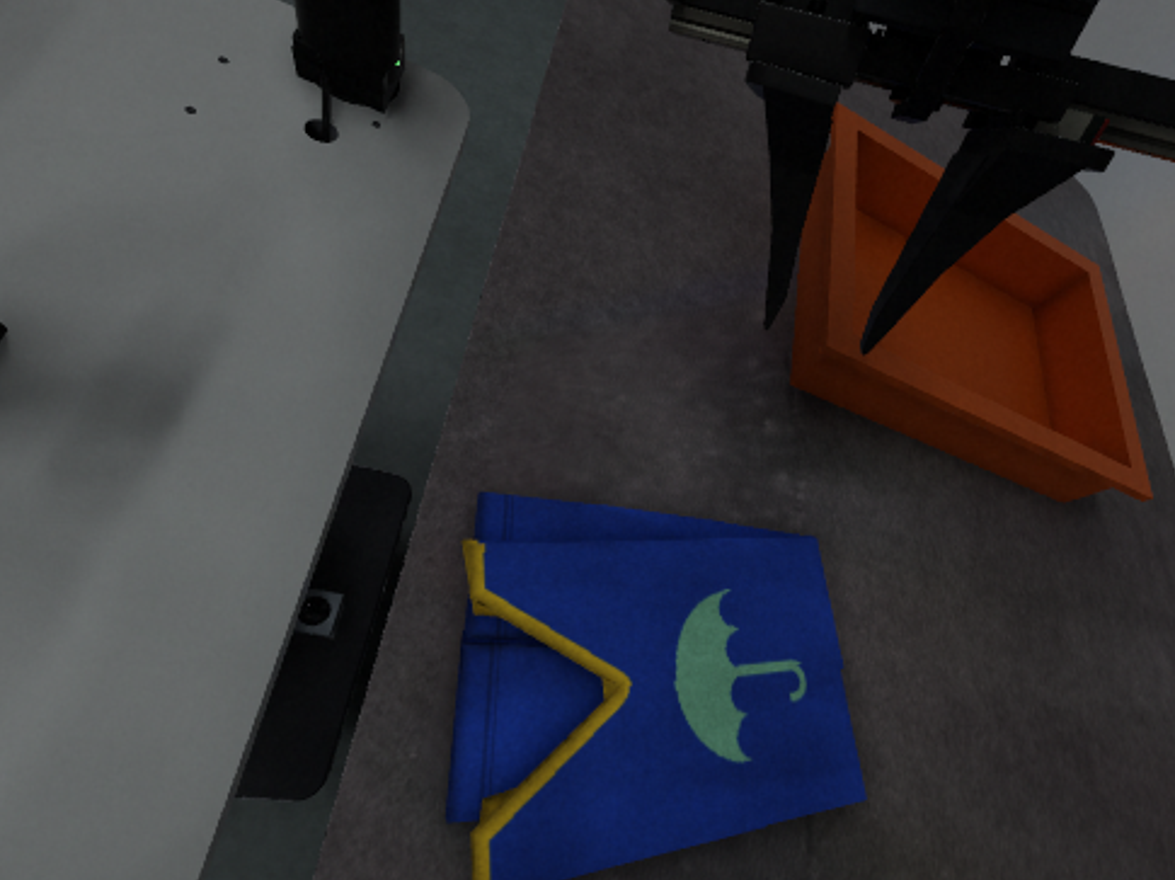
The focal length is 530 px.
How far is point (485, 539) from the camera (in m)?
0.290
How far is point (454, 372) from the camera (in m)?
1.141
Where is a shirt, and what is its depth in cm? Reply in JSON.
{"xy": [677, 687], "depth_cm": 29.4}
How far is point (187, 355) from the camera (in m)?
0.275
